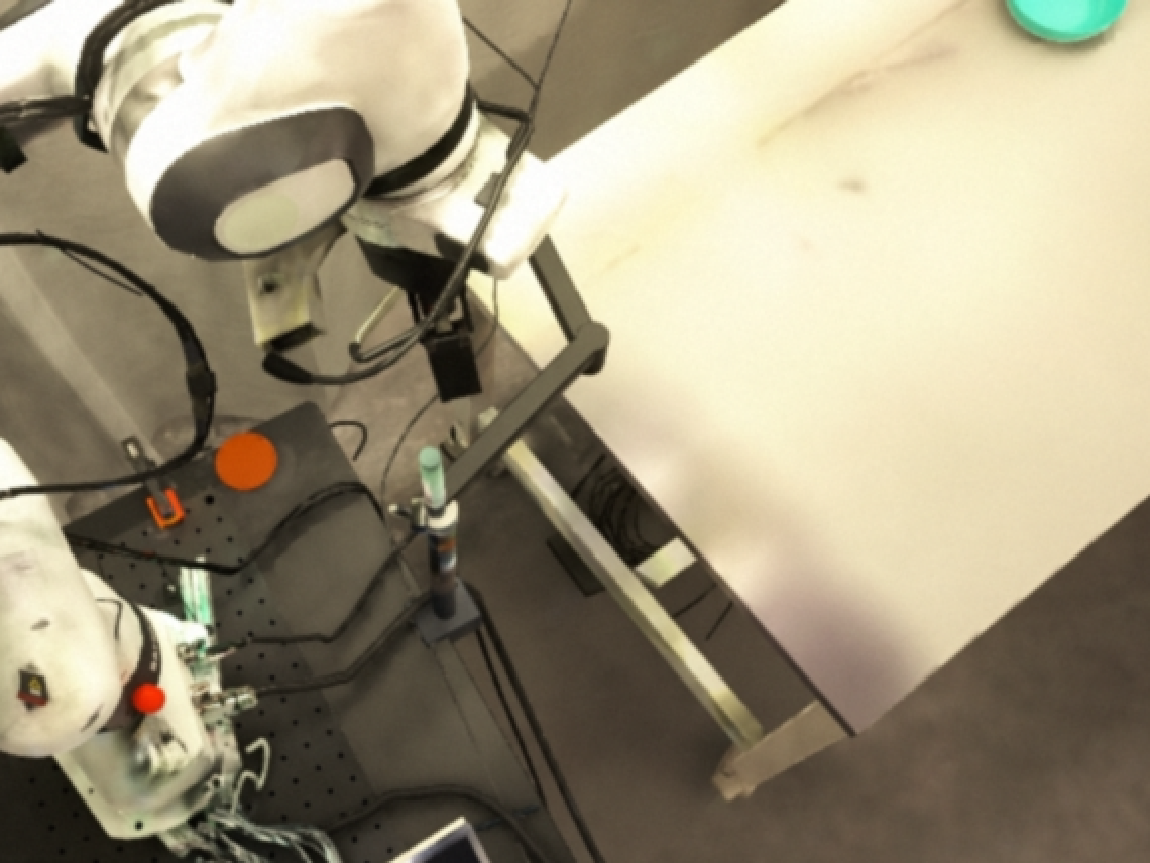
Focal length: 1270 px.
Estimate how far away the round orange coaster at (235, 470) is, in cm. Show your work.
Real size ≈ 6.6 cm
Edges: (215, 460), (275, 460)
Apparent size = 275 - 215 = 60 px
Depth = focal length × real size / apparent size = 1270 × 6.6 / 60 = 139.7 cm
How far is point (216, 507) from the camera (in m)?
1.351
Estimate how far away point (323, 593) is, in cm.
132.4
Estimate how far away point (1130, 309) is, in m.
1.511
